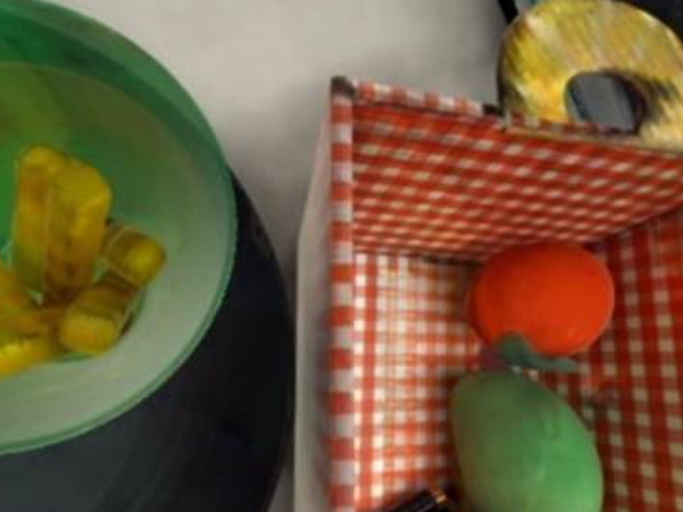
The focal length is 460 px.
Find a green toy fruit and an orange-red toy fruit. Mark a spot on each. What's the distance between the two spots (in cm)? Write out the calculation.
Green toy fruit: pixel (525, 476), depth ≈ 18.0 cm
Orange-red toy fruit: pixel (506, 295), depth ≈ 18.3 cm
Gap in the image plane ≈ 7.1 cm
Depth gap = 18.3 − 18.0 = 0.3 cm
Total distance = √(gap in the image plane² + depth gap²) = √(7.1² + 0.3²) = 7.1 cm
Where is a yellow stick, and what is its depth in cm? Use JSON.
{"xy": [134, 253], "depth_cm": 11.9}
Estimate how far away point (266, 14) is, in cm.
23.1
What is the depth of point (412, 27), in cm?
25.6
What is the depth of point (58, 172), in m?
0.10
